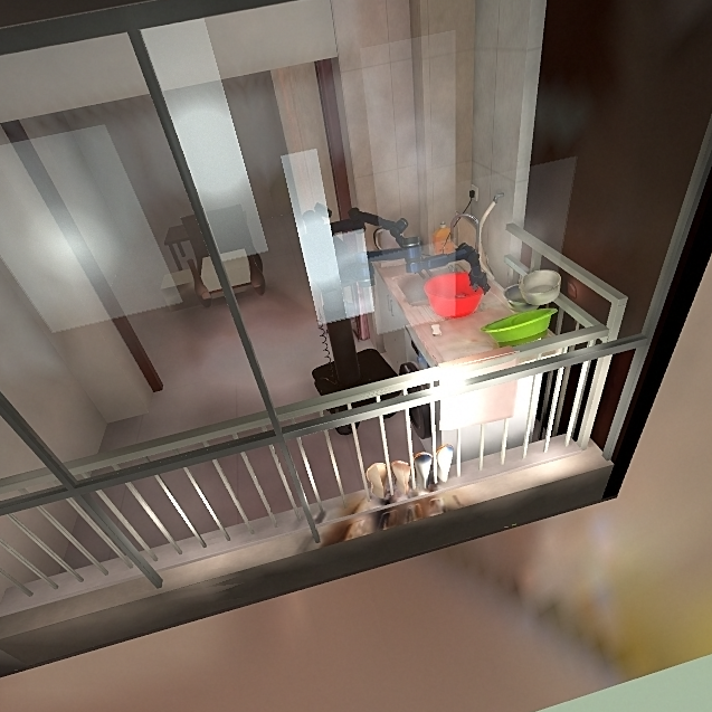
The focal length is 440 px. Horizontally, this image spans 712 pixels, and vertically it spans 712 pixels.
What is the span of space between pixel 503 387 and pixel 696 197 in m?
0.960

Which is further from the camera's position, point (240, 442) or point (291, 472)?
point (291, 472)

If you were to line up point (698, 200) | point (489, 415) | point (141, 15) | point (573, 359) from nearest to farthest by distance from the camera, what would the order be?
point (141, 15)
point (698, 200)
point (573, 359)
point (489, 415)

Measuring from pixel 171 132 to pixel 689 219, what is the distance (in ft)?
5.504

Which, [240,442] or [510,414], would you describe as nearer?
[240,442]

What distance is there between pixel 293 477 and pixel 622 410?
159.2cm

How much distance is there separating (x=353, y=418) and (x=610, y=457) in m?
1.508

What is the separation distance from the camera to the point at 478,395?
199.5 centimetres

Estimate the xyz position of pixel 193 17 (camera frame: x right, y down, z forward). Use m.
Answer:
(-0.348, -0.721, 0.952)

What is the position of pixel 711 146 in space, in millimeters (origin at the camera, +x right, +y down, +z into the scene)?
(1120, -652, 1416)

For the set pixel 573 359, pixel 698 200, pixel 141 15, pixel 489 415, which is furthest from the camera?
pixel 489 415

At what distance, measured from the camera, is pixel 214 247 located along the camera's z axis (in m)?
1.234

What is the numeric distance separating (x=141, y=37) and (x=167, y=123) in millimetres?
164

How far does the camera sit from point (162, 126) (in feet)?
3.438

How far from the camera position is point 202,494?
6.503 feet

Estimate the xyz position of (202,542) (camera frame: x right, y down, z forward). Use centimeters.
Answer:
(-77.6, 95.7, 218.0)

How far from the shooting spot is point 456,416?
2060mm

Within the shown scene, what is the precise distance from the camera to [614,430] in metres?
2.215

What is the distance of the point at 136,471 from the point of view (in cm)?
164.8

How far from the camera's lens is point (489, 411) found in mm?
2071

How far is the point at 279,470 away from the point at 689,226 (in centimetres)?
186.4

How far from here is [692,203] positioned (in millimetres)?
1523
